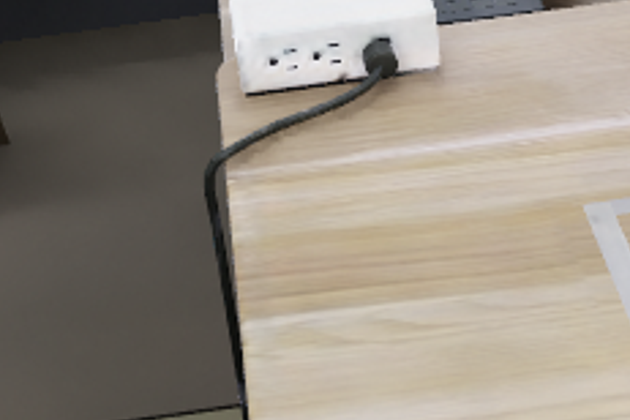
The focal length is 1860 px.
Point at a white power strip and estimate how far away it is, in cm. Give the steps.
Location: (405, 17)
Edge pixels: (235, 47), (436, 20)
Size in the image = √((436 − 235)² + (47 − 20)²) = 203 px
Physical size ≈ 13.9 cm
Distance from the camera = focal length × physical size ÷ size in the image = 1860 × 13.9 ÷ 203 = 127.4 cm
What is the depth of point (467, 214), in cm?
112.6
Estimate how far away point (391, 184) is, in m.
1.167
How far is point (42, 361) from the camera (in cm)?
252.3
